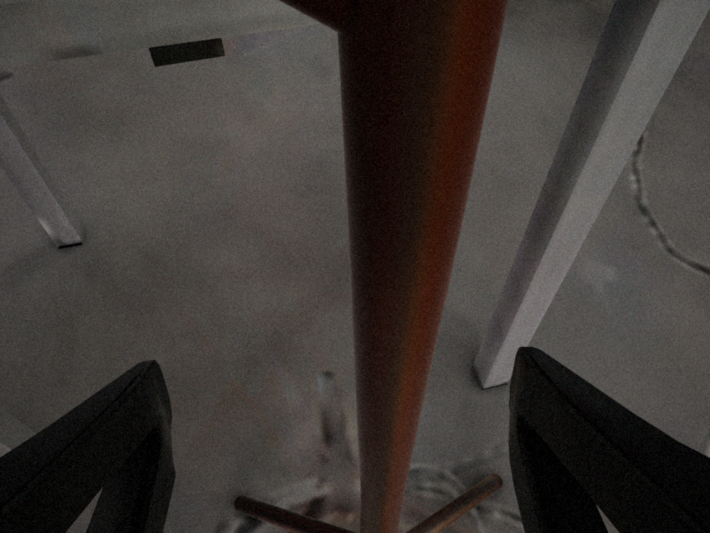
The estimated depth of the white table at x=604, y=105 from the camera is 45.4 centimeters.
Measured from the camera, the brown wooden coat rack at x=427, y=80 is 10.0 centimeters away.
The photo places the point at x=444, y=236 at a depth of 14.1 centimeters.
